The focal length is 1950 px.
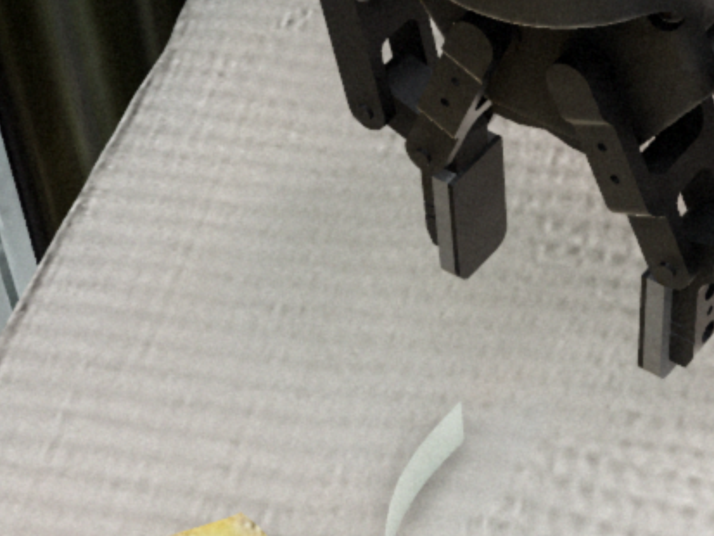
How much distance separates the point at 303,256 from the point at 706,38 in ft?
0.90

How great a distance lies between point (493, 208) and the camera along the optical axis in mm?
518

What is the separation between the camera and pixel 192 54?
74.5cm

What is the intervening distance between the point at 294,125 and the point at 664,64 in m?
0.31

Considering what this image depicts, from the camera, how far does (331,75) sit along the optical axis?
2.396 ft

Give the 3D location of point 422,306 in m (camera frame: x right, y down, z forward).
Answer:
(0.022, 0.013, 0.645)

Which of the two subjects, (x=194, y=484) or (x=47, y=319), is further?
(x=47, y=319)

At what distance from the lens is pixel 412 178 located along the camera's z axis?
68.8 centimetres

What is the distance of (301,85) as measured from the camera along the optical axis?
2.387 feet

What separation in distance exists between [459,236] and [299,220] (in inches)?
6.92

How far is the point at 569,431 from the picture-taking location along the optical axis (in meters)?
0.60

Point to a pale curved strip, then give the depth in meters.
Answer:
(407, 493), 0.582 meters

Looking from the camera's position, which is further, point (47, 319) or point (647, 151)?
point (47, 319)

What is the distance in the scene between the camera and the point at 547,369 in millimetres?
622

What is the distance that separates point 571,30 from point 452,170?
7.8 centimetres

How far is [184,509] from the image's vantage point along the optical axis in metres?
0.60

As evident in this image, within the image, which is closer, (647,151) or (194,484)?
(647,151)

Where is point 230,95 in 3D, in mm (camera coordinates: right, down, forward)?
(-47, -64, 726)
